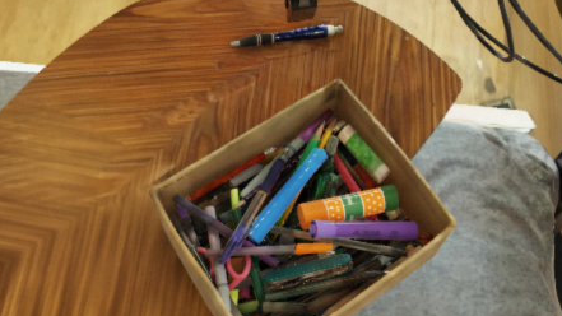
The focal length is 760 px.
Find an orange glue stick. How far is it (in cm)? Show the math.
Location: (335, 207)
Endpoints: (327, 211), (398, 196)
Size in pixels = sqrt((398 - 327)^2 + (211 - 196)^2) = 73 px
True size ≈ 7.7 cm
Distance from the camera = focal length * true size / size in pixels = 760 * 7.7 / 73 = 80.2 cm
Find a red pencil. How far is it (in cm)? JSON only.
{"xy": [227, 177], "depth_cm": 80.7}
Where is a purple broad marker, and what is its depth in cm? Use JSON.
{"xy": [382, 231], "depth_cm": 78.1}
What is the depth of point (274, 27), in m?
0.963
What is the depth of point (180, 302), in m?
0.800
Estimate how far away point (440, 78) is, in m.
0.955
